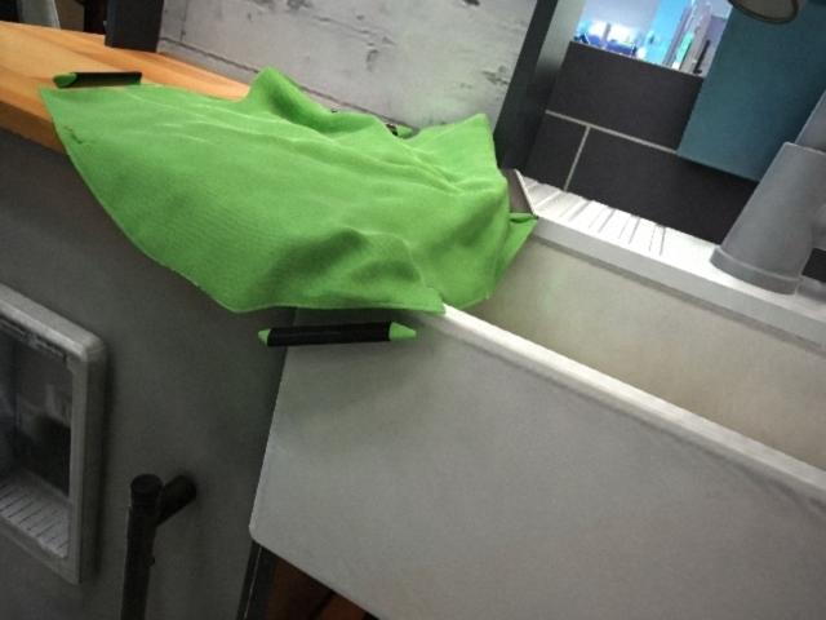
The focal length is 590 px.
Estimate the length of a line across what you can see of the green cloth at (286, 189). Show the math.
Physical size ≈ 22.2 cm
Edges: (90, 188), (527, 191)
Apparent size = √((527 - 90)² + (191 - 188)²) = 437 px
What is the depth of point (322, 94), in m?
0.47
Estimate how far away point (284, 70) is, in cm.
47.7
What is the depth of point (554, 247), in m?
0.35
